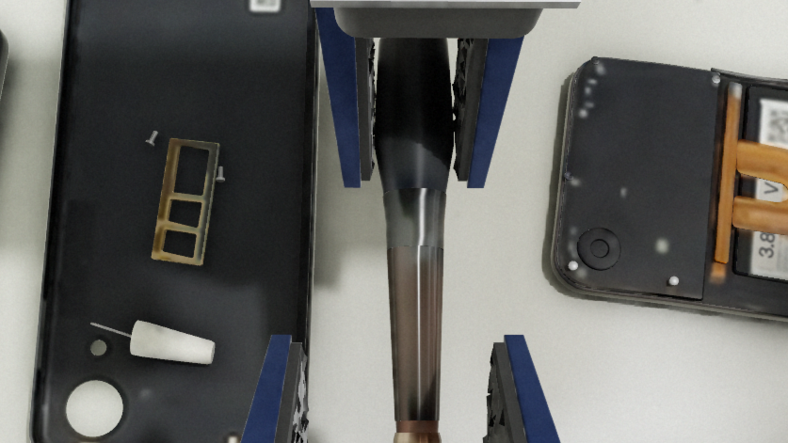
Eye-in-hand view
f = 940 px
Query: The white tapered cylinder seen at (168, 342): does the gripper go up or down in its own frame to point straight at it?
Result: Down
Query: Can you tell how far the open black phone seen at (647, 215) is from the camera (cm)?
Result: 27.5cm
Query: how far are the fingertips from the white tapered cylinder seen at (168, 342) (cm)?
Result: 10.6cm
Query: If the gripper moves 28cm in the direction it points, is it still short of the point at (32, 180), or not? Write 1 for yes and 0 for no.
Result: 0
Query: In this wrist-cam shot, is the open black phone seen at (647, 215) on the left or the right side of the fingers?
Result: Right
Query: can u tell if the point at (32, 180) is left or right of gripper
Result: Left
